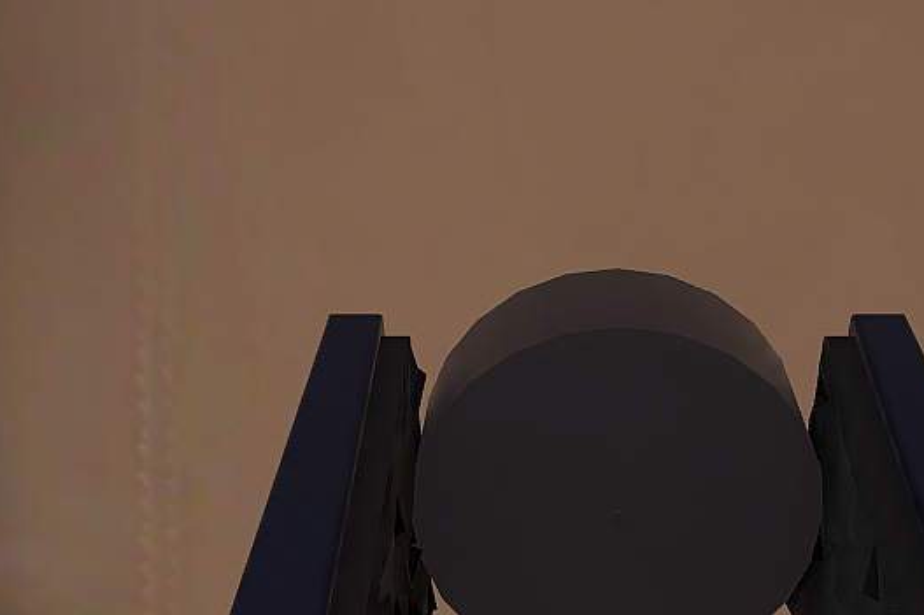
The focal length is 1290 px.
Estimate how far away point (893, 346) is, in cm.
8.5
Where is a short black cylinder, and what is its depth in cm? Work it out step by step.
Location: (612, 428)
Opposite edges: (419, 449), (813, 449)
Apparent size = 813 − 419 = 394 px
True size ≈ 2.6 cm
Depth = focal length × true size / apparent size = 1290 × 2.6 / 394 = 8.5 cm
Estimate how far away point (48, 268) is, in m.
0.189
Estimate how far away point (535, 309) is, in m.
0.087
